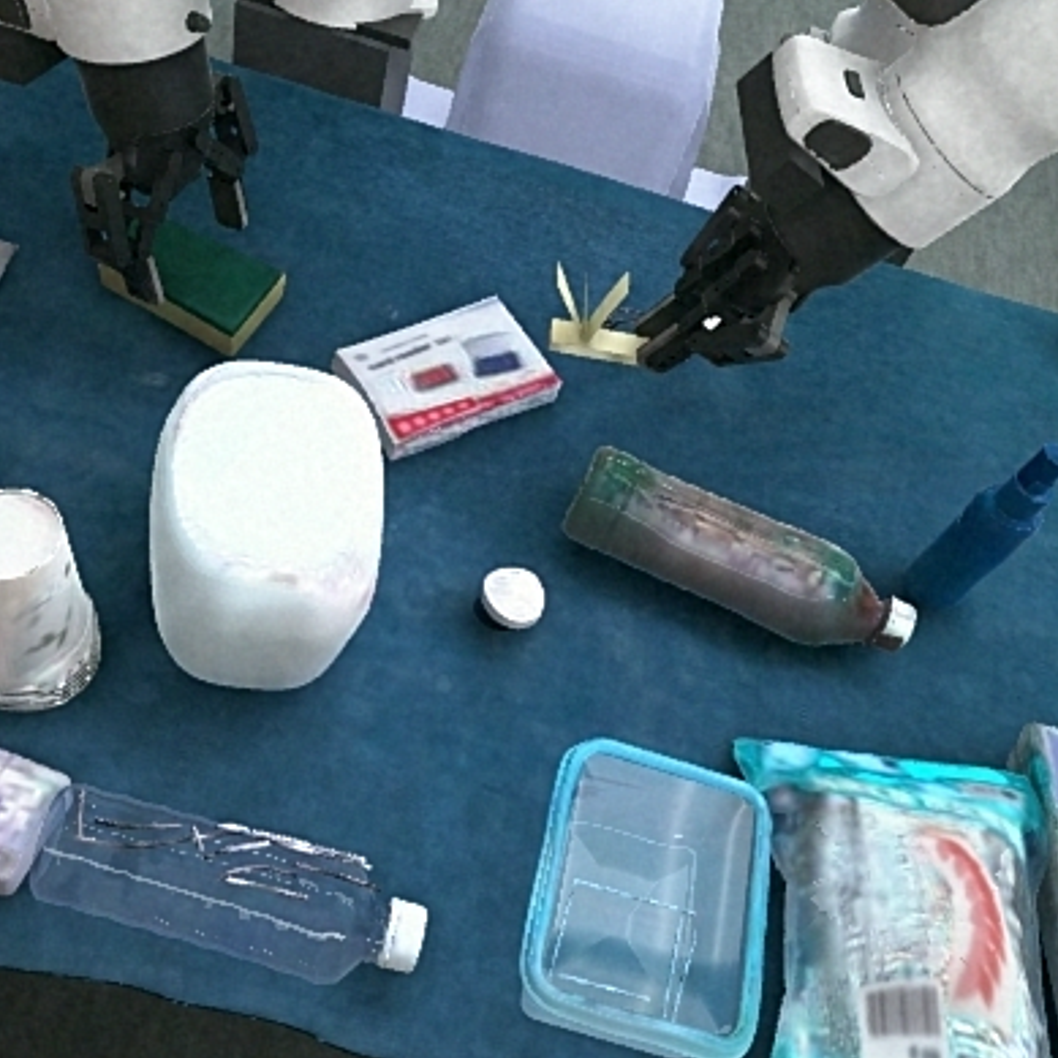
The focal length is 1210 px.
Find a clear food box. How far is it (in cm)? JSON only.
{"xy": [675, 964], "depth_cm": 57.6}
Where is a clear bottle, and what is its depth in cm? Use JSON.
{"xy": [145, 852], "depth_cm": 56.1}
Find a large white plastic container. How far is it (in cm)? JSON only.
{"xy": [221, 586], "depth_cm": 57.6}
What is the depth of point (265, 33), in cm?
106.8
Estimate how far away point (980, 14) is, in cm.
57.3
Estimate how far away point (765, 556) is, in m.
0.73
